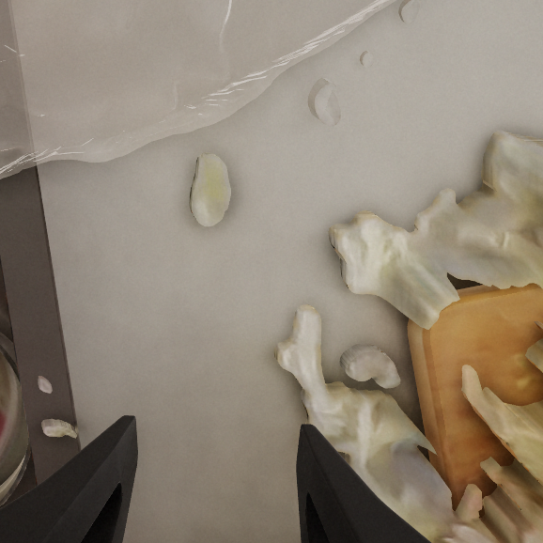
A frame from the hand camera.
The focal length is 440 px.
The separation between the fingertips and the clear plastic bag at pixel (42,66) measures 15 centimeters.
From where the picture was taken, the cabbage shred at pixel (208,180) is about 19 centimeters away.
Lining the jaws up with the cabbage shred at pixel (208,180) requires a translation of 1 centimeter left and 4 centimeters up.
